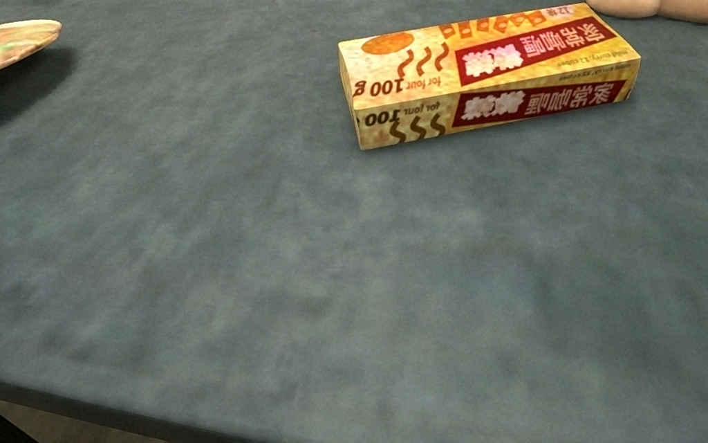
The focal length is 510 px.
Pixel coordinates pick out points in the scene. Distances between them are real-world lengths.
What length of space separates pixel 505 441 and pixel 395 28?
0.285 metres

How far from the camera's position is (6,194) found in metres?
0.267

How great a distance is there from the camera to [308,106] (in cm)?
30.1

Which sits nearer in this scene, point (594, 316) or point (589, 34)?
point (594, 316)

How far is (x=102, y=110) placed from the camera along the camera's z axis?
31.5 cm

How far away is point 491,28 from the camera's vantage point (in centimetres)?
29.6

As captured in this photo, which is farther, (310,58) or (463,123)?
(310,58)

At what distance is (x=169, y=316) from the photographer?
20.6cm

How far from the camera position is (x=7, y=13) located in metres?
0.428

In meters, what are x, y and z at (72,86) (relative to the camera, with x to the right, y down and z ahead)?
(-0.185, -0.088, 0.337)

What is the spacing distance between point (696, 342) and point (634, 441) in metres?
0.048

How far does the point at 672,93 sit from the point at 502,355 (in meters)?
0.198

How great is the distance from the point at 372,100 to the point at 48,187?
17.4 centimetres

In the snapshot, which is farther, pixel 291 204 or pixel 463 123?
pixel 463 123

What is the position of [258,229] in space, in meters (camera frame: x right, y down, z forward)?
(-0.044, 0.004, 0.236)

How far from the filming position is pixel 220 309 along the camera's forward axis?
0.679 feet

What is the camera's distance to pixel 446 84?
0.260 metres

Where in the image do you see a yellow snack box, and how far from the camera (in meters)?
(422, 79), 0.265 meters
